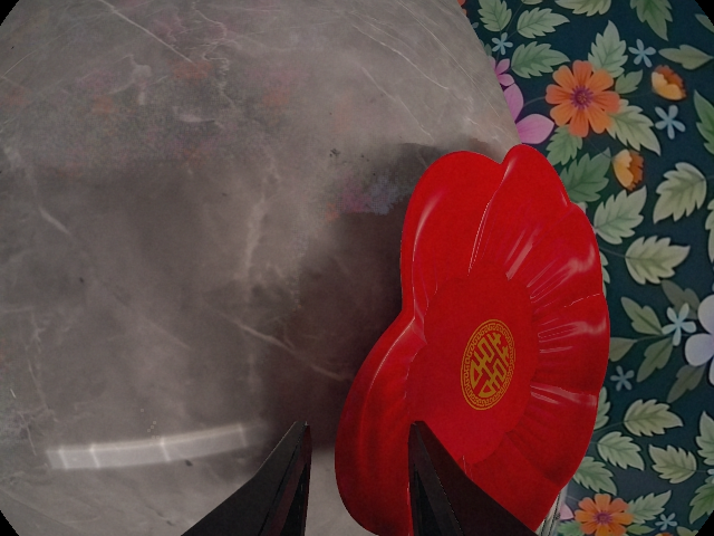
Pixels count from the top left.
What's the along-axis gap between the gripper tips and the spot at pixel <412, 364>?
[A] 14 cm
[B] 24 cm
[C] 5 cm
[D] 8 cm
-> C
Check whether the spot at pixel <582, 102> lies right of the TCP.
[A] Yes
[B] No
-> A
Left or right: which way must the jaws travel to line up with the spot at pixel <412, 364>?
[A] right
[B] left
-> A
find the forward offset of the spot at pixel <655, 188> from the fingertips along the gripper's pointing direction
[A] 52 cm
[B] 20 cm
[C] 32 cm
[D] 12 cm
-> D
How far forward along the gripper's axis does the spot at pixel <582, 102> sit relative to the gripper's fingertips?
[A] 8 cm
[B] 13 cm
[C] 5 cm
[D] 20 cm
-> D
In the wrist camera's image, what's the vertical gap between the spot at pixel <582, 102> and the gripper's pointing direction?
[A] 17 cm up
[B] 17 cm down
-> A
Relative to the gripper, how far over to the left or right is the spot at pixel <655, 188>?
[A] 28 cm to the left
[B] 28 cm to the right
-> B
